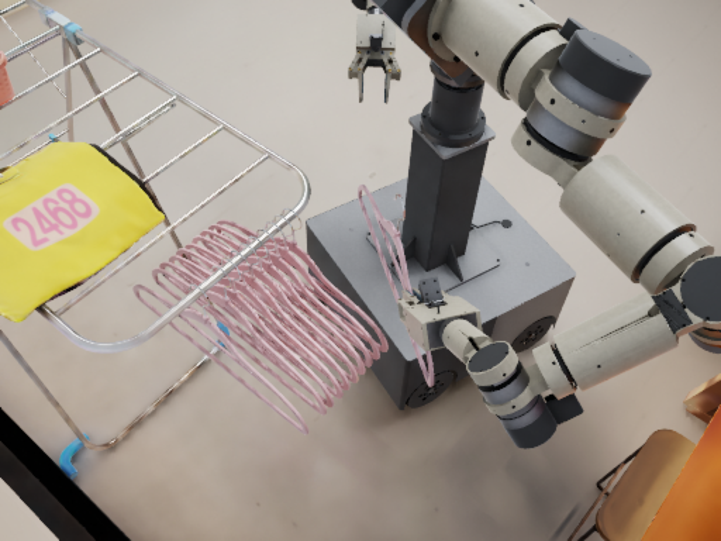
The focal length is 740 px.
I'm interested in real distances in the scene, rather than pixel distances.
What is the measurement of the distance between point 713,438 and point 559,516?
757mm

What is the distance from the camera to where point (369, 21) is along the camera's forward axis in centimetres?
154.5

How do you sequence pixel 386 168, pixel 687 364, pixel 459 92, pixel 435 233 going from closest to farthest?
pixel 459 92 → pixel 435 233 → pixel 687 364 → pixel 386 168

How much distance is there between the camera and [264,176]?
8.001ft

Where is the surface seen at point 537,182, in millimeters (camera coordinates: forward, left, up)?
(2454, -583, 291)

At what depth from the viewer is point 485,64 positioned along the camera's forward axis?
100.7 centimetres

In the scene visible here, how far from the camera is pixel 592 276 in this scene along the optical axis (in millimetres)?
2215

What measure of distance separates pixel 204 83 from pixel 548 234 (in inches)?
53.29

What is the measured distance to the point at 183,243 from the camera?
2257 millimetres

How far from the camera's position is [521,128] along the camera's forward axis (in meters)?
0.980

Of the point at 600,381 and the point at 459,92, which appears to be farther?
the point at 459,92

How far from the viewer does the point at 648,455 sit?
4.600ft

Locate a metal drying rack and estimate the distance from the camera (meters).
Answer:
(61, 24), 1.478 meters

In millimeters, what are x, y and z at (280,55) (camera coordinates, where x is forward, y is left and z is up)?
(2839, 304, 821)

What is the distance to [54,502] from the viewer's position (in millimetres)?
1759

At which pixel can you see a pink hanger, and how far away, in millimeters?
[396, 237], 1155 millimeters

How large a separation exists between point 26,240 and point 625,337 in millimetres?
848

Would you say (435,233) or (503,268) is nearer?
(435,233)

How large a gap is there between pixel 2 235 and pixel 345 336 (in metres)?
0.562
